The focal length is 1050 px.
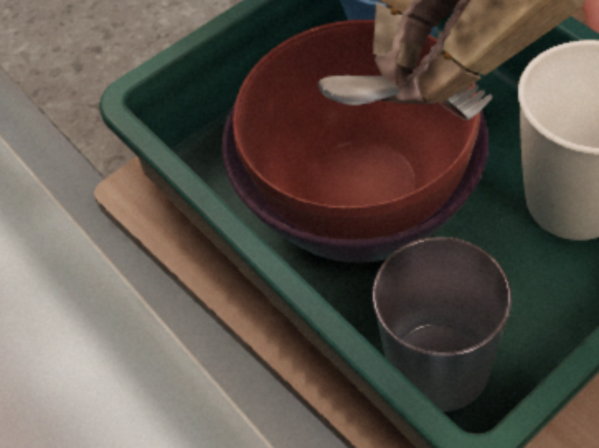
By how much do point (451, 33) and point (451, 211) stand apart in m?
0.189

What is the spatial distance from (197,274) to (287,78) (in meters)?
0.134

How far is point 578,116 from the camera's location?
0.645 m

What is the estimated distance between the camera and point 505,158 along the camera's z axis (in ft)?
2.254

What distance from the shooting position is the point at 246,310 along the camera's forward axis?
0.640 metres

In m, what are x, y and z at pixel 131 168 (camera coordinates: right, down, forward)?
(-0.112, -0.037, 0.712)

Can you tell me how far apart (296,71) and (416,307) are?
0.165 meters

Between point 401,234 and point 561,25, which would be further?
point 561,25

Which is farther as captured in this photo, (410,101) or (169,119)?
(169,119)

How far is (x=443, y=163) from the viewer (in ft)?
2.097

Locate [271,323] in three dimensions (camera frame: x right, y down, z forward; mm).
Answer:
(-16, 59, 634)

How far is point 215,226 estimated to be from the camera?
589 mm

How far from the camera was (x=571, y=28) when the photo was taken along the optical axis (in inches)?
25.78

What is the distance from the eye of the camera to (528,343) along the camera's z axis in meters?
0.607

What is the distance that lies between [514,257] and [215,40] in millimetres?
235

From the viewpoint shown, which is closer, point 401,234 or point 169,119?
point 401,234

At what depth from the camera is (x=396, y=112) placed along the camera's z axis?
66.8 cm

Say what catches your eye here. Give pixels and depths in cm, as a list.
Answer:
- metal fork (370, 89): 39.5 cm
- white cup (594, 139): 65.5 cm
